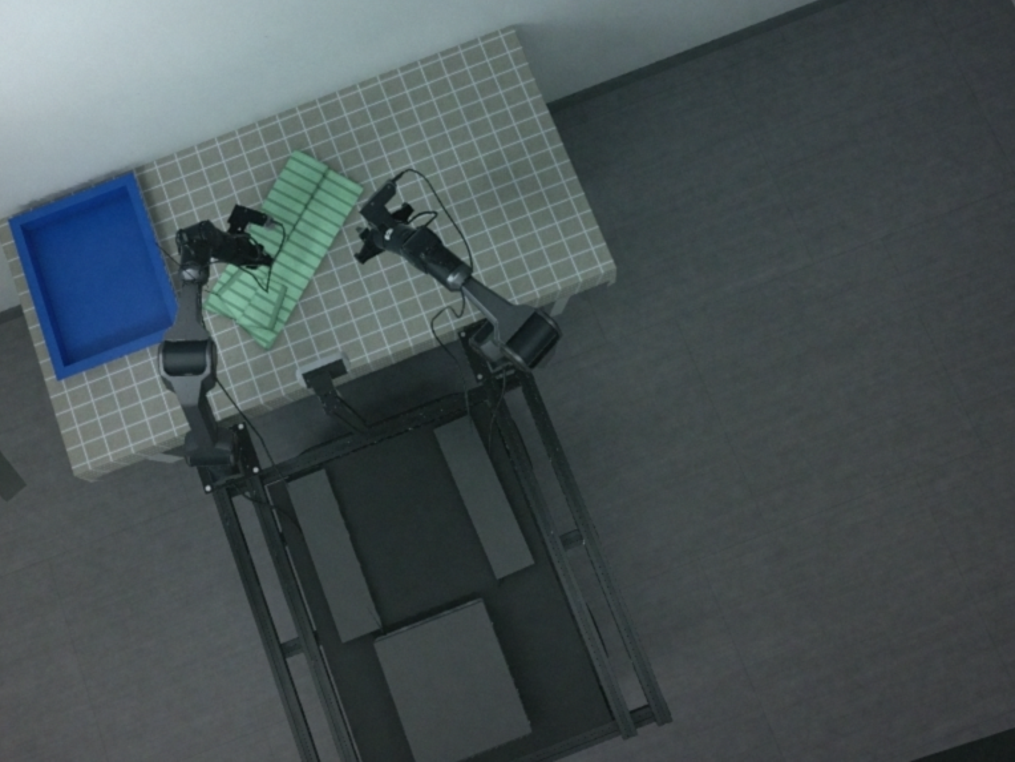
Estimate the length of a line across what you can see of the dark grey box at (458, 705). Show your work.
Physical size ≈ 26.4 cm
Edge pixels: (426, 619), (477, 755)
Size in the image = √((477 - 426)² + (755 - 619)²) = 145 px
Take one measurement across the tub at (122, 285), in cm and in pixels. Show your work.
Physical size ≈ 36.5 cm
Edge pixels: (68, 196), (122, 356)
Size in the image = √((122 - 68)² + (356 - 196)²) = 169 px
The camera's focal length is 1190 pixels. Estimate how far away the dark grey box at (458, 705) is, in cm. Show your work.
Depth = focal length · physical size / size in the image = 1190 · 26.4 / 145 = 216.7 cm
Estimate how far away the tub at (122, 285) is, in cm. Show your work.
Depth = focal length · physical size / size in the image = 1190 · 36.5 / 169 = 257.0 cm
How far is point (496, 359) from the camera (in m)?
2.27
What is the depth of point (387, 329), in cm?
248.6
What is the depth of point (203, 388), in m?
2.09
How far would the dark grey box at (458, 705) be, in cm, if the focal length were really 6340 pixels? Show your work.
Depth = focal length · physical size / size in the image = 6340 · 26.4 / 145 = 1154.3 cm
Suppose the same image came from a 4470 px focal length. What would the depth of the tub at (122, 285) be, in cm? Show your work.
Depth = focal length · physical size / size in the image = 4470 · 36.5 / 169 = 965.4 cm
